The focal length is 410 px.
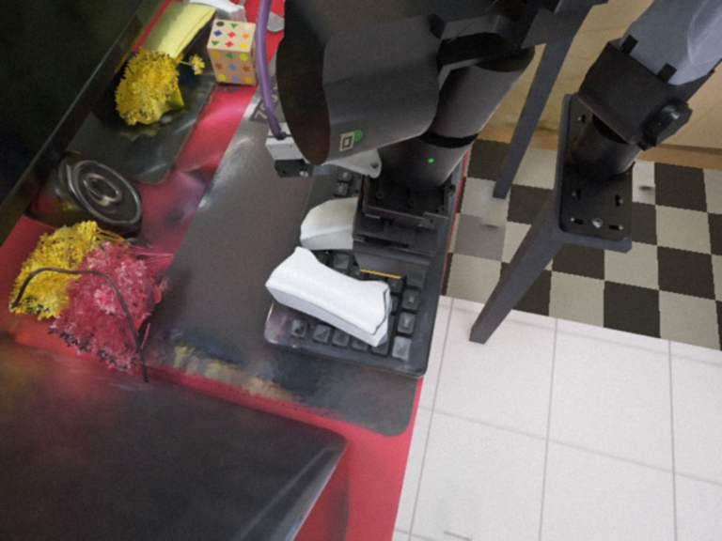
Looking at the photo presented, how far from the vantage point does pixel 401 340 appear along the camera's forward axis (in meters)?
0.384

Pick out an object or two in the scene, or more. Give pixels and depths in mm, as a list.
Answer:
- red artificial flowers (100, 327): 357 mm
- yellow artificial flowers (142, 102): 511 mm
- pale yellow paper (187, 24): 540 mm

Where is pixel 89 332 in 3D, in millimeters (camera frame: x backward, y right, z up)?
(-352, -233, -53)

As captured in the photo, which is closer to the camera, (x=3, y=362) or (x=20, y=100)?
(x=3, y=362)

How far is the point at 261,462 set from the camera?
24.0 centimetres

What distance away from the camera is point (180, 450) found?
230mm

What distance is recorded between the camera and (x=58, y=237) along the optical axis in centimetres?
42.3

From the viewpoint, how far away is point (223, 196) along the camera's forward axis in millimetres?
503

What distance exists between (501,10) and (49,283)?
1.503 feet

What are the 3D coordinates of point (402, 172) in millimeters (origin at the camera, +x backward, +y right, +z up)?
(-274, 28, 66)

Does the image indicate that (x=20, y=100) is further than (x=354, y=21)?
Yes

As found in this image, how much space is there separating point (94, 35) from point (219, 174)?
0.187m

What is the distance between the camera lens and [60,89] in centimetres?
41.7

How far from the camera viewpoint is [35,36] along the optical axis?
0.386m

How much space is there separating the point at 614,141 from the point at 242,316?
41.9cm

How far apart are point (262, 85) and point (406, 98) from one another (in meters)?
0.105

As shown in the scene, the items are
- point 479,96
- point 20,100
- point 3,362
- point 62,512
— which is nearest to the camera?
point 62,512

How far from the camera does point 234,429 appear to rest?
299 millimetres
